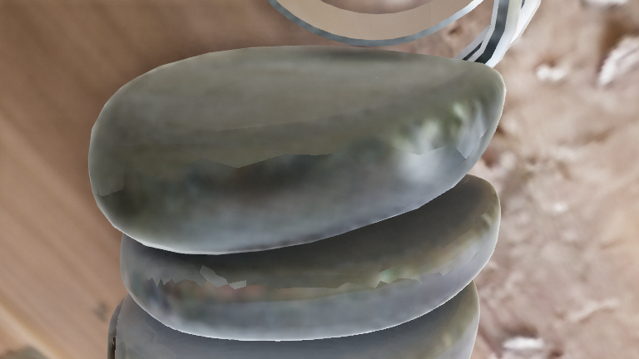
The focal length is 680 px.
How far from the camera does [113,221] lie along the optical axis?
0.06 m

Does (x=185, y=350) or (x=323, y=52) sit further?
(x=323, y=52)

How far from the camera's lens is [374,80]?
2.59 inches

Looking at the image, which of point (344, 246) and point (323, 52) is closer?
point (344, 246)

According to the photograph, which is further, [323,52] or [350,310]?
[323,52]

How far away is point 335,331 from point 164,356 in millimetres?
18

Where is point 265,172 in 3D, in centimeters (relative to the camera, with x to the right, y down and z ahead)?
(-0.4, -0.1, 5.4)

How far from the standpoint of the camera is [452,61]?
7.6cm

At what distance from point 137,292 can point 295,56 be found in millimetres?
34

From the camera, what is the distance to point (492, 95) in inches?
2.58

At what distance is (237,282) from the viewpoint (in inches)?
2.25

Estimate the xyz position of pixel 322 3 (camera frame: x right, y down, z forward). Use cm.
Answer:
(0.0, -2.2, 8.5)

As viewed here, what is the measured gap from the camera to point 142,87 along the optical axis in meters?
0.07

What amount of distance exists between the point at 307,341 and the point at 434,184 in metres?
0.02

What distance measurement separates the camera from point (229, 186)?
0.05 m

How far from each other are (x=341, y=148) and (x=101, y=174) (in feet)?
0.07

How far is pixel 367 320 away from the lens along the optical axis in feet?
0.19

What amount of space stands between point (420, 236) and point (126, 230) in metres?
0.03

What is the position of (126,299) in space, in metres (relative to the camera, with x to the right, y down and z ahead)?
(-0.021, 0.013, 0.074)

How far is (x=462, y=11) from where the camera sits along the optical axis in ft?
0.24
